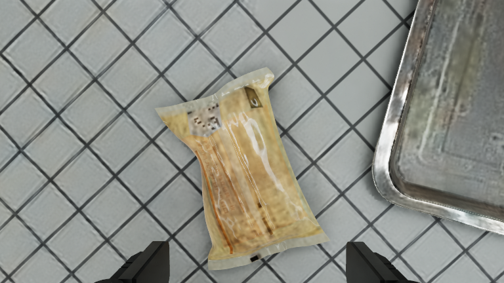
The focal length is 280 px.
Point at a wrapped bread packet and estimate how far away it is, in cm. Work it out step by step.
Pixel: (235, 128)
Endpoints: (214, 93), (269, 254)
Span in the image = √((269 − 214)² + (254 − 93)²) = 170 px
Real span ≈ 14.6 cm
Depth = focal length × real span / span in the image = 280 × 14.6 / 170 = 24.0 cm
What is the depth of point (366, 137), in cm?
25.4
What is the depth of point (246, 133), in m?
0.223
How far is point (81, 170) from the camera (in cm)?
26.0
